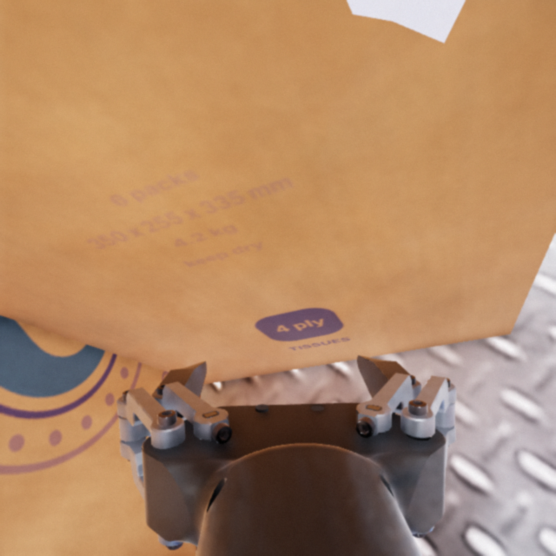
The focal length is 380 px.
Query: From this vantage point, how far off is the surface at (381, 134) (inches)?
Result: 4.2 inches.
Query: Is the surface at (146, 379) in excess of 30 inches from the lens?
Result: No.
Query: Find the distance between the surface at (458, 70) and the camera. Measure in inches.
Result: 3.6 inches.
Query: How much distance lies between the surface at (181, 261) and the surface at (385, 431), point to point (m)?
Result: 0.102 metres.
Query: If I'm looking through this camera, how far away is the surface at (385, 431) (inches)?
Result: 4.6 inches.
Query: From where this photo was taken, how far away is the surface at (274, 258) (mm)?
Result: 164 millimetres.
